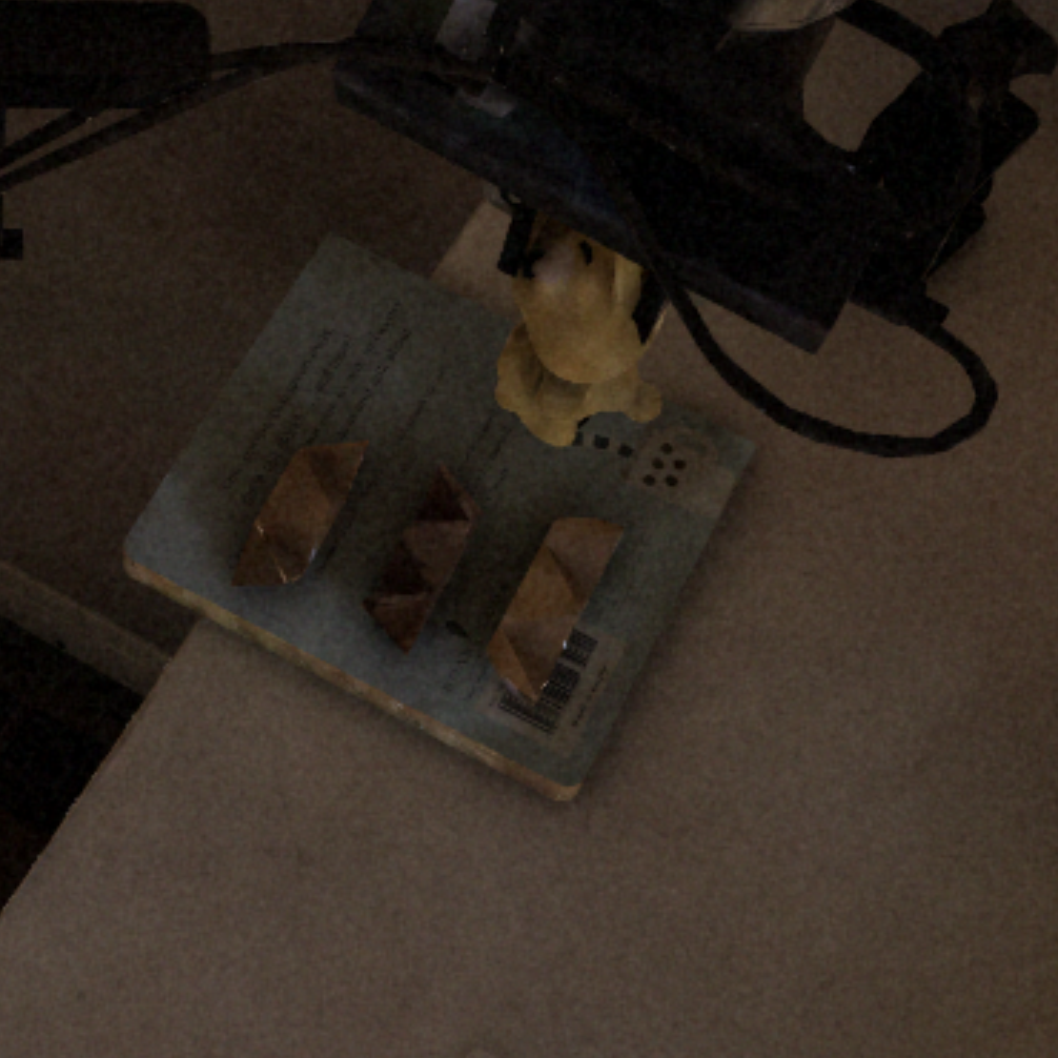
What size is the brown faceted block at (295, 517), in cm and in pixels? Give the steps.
Actual size ≈ 5.9 cm
Edge pixels: (257, 585), (338, 443)
Size in the image = √((338 − 257)² + (585 − 443)²) = 163 px
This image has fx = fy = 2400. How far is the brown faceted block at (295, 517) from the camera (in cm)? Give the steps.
Depth = focal length × actual size ÷ size in the image = 2400 × 5.9 ÷ 163 = 86.9 cm
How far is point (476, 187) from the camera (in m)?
1.279
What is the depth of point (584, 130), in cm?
55.5
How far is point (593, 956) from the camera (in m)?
0.802
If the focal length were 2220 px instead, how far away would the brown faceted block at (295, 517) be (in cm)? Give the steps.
Depth = focal length × actual size ÷ size in the image = 2220 × 5.9 ÷ 163 = 80.4 cm
